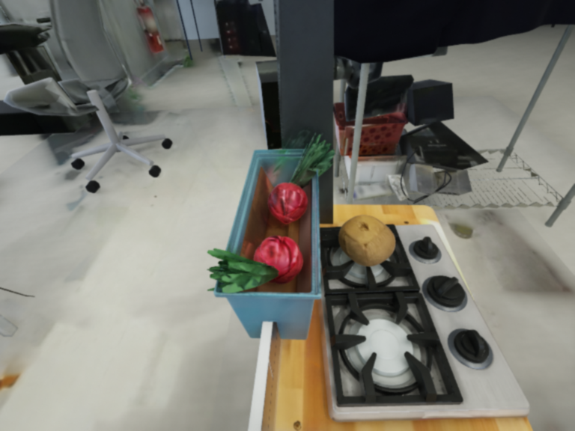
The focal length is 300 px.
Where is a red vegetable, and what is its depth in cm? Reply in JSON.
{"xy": [272, 257], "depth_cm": 30.8}
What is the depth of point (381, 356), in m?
0.370
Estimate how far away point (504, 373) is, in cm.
35.2
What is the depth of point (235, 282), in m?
0.269
